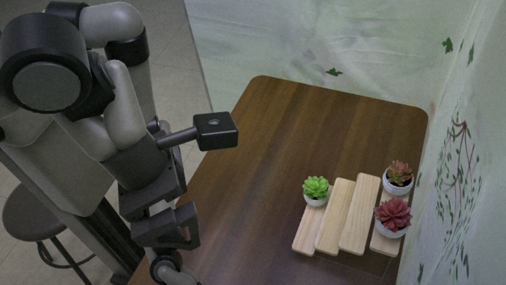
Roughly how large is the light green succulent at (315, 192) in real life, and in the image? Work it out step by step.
Real size: about 7.4 cm
Edges: (315, 176), (315, 206)
Size in pixels = 206 - 176 = 30 px
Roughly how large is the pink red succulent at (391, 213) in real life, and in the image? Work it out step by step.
Real size: about 6.9 cm
Edges: (387, 201), (400, 236)
Size in pixels = sqrt((400 - 387)^2 + (236 - 201)^2) = 37 px
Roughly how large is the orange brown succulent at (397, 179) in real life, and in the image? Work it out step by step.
Real size: about 6.8 cm
Edges: (389, 192), (407, 165)
Size in pixels = sqrt((407 - 389)^2 + (192 - 165)^2) = 32 px
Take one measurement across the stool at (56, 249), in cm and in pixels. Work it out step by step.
Real size: about 49.3 cm
Edges: (6, 199), (90, 282)
Size in pixels = sqrt((90 - 6)^2 + (282 - 199)^2) = 118 px
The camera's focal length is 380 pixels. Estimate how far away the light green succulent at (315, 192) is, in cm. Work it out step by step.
Distance = focal length * real size / size in pixels = 380 * 7.4 / 30 = 93.7 cm
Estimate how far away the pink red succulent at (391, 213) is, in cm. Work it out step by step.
Distance = focal length * real size / size in pixels = 380 * 6.9 / 37 = 70.9 cm
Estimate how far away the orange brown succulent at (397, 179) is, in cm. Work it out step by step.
Distance = focal length * real size / size in pixels = 380 * 6.8 / 32 = 80.8 cm
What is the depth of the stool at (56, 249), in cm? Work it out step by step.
Distance = focal length * real size / size in pixels = 380 * 49.3 / 118 = 158.8 cm
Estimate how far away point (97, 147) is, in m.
0.361
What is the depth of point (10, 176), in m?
2.175
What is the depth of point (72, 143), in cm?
77.9
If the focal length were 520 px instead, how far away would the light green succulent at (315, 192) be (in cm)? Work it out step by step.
Distance = focal length * real size / size in pixels = 520 * 7.4 / 30 = 128.3 cm
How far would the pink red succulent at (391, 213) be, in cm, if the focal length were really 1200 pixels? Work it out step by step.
Distance = focal length * real size / size in pixels = 1200 * 6.9 / 37 = 223.8 cm
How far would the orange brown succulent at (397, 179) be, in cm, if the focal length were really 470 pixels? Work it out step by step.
Distance = focal length * real size / size in pixels = 470 * 6.8 / 32 = 99.9 cm
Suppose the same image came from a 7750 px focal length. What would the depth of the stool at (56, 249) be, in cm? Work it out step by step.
Distance = focal length * real size / size in pixels = 7750 * 49.3 / 118 = 3237.9 cm
